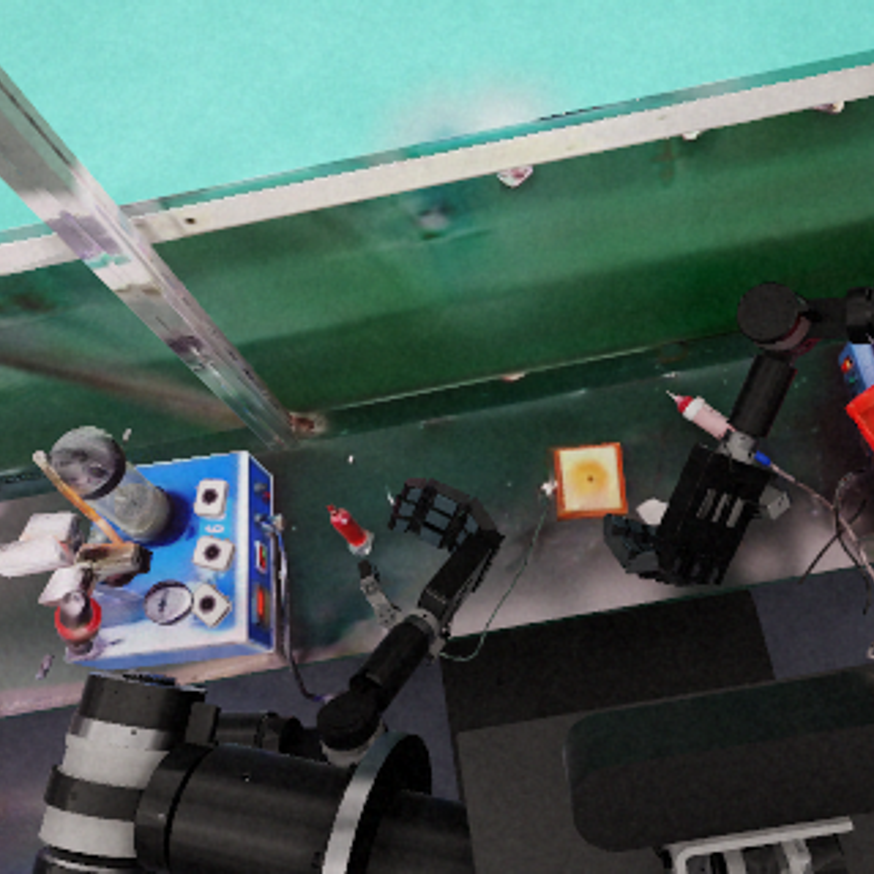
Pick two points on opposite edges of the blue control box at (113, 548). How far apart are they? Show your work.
Physical size: about 32.1 cm
Opposite edges: (14, 542), (272, 559)
Apparent size = sqrt((272 - 14)^2 + (559 - 542)^2) = 259 px
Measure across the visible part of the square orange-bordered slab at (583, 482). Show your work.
Physical size: about 10.3 cm
Opposite edges: (549, 487), (622, 478)
Apparent size = sqrt((622 - 549)^2 + (487 - 478)^2) = 74 px
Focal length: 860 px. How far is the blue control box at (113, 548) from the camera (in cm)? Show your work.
Depth = focal length * physical size / apparent size = 860 * 32.1 / 259 = 106.6 cm
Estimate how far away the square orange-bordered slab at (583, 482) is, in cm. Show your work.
Depth = focal length * physical size / apparent size = 860 * 10.3 / 74 = 119.7 cm
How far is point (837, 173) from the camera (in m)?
1.364
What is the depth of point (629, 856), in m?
0.505
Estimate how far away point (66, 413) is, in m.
1.378
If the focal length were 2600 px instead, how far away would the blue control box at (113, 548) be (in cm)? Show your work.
Depth = focal length * physical size / apparent size = 2600 * 32.1 / 259 = 322.2 cm
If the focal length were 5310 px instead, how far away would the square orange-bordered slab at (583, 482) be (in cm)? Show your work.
Depth = focal length * physical size / apparent size = 5310 * 10.3 / 74 = 739.1 cm
